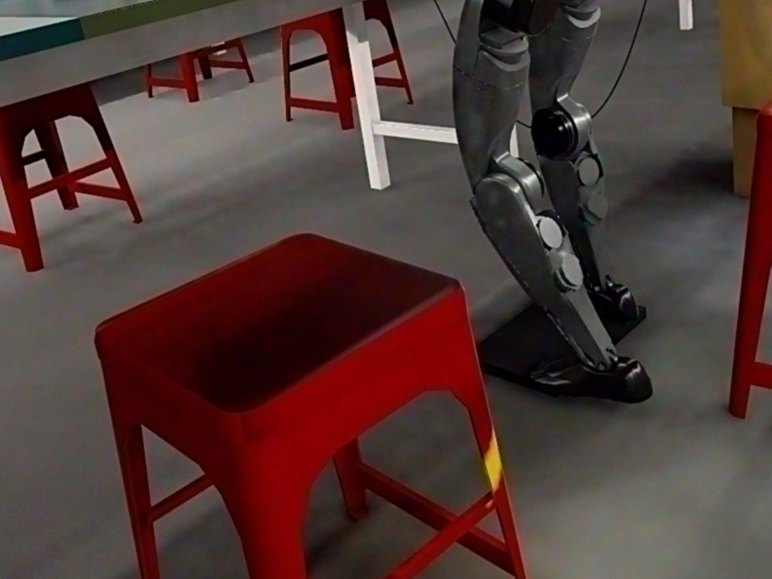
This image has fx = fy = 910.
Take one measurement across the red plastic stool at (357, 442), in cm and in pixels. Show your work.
True size ≈ 41.7 cm
Endpoints: (123, 488), (490, 416)
Apparent size = √((490 − 123)² + (488 − 416)²) = 374 px
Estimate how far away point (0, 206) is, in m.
2.810
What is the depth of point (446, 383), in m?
0.898
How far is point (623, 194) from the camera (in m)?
2.230
